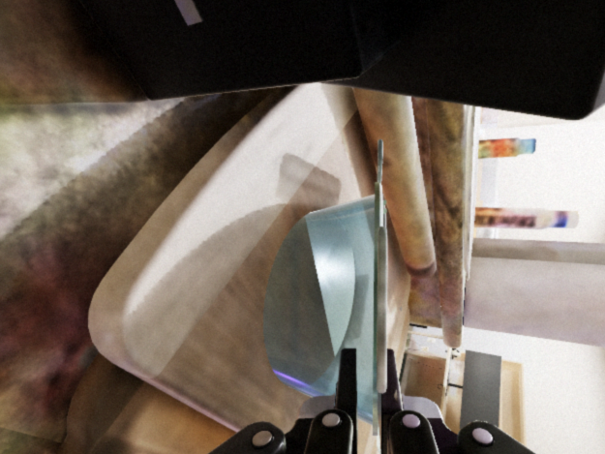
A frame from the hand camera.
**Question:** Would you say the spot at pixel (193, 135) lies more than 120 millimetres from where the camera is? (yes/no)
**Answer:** yes

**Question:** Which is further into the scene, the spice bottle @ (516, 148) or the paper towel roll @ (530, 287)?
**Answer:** the spice bottle

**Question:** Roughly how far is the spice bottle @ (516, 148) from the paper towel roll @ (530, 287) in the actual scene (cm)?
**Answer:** approximately 29.8 centimetres

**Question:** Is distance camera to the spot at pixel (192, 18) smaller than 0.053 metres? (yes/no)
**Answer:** no

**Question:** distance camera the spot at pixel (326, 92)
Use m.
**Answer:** approximately 0.204 metres

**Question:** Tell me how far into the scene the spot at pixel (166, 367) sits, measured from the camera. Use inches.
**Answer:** approximately 4.5 inches

